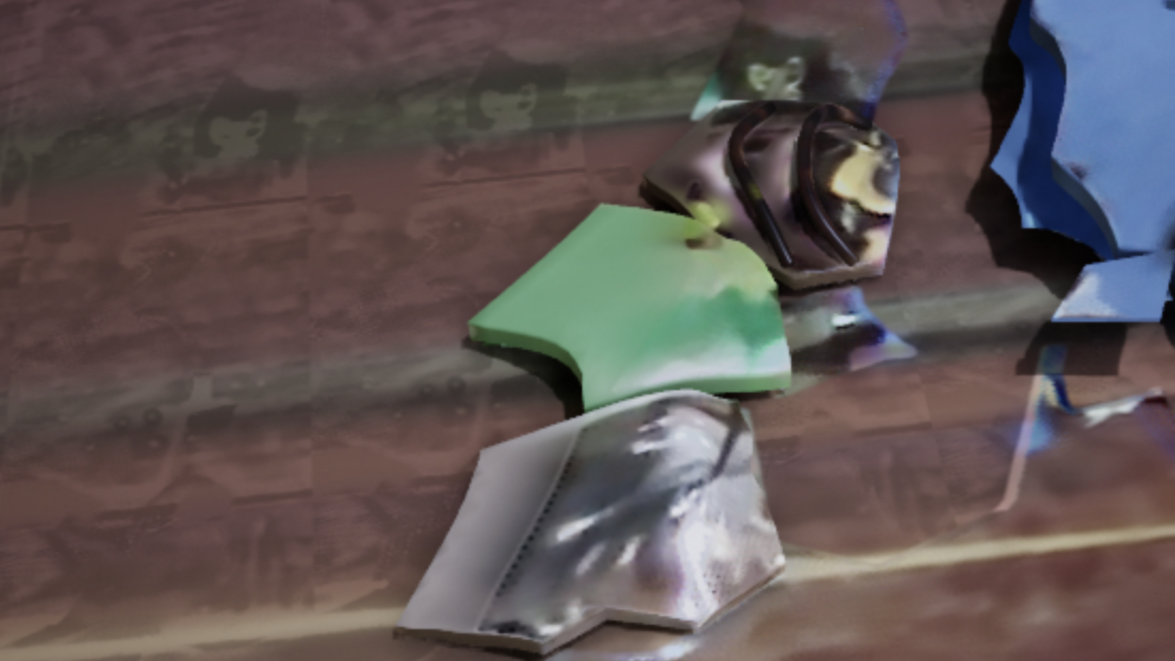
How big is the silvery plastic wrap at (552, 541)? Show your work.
True span: about 12.4 cm
Endpoints: (424, 574), (761, 490)
Span in pixels = sqrt((761 - 424)^2 + (574 - 490)^2) = 347 px
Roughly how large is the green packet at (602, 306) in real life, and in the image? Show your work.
True span: about 11.9 cm
Endpoints: (467, 324), (776, 285)
Span in pixels = sqrt((776 - 467)^2 + (324 - 285)^2) = 311 px
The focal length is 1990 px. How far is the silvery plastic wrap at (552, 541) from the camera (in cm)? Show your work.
Depth = focal length * true span / span in pixels = 1990 * 12.4 / 347 = 71.1 cm
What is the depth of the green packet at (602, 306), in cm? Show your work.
Depth = focal length * true span / span in pixels = 1990 * 11.9 / 311 = 76.1 cm
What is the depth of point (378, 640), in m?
0.69
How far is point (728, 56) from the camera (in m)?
0.86
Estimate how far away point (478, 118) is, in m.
0.84
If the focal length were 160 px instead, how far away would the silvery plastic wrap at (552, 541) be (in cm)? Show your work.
Depth = focal length * true span / span in pixels = 160 * 12.4 / 347 = 5.7 cm
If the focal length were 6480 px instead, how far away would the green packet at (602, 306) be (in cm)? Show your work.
Depth = focal length * true span / span in pixels = 6480 * 11.9 / 311 = 247.9 cm
